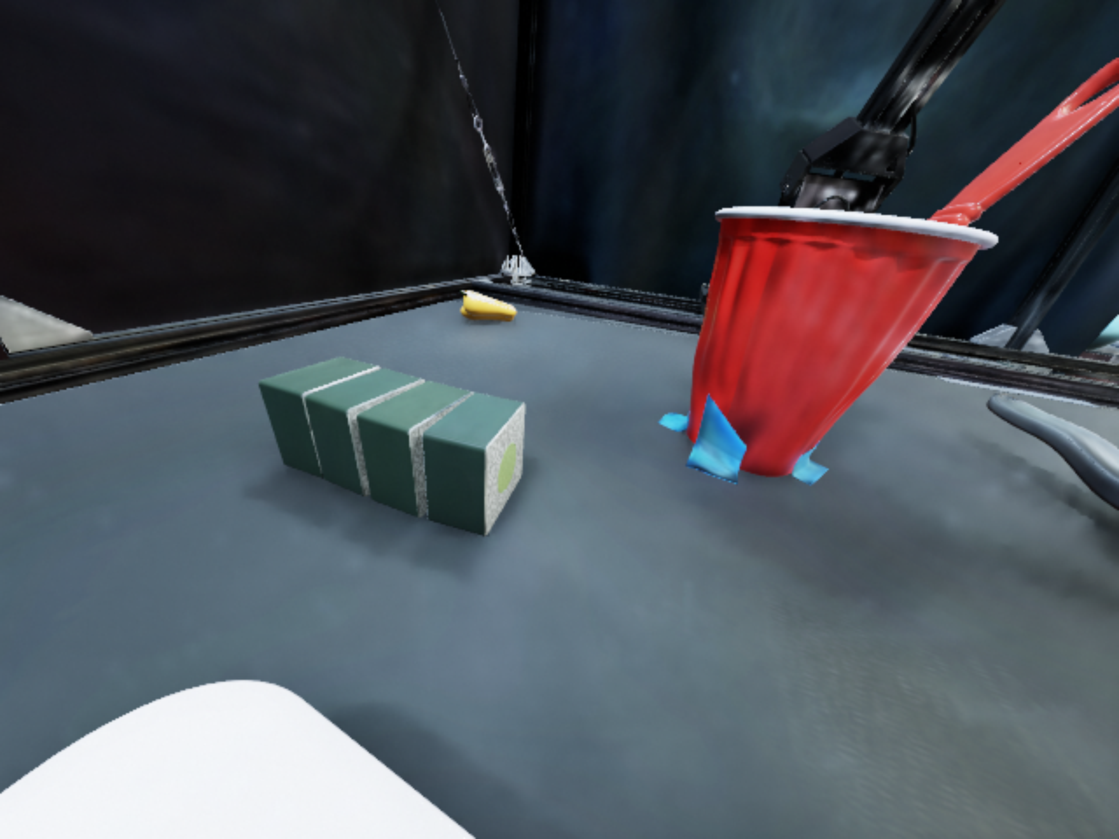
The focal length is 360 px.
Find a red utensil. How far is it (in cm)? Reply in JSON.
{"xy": [979, 198], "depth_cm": 14.0}
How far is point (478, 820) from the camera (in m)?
0.07
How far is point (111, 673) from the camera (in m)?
0.08
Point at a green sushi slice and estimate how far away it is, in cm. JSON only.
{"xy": [331, 436], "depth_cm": 12.7}
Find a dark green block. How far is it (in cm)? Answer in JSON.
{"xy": [476, 495], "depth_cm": 11.7}
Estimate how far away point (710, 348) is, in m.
0.17
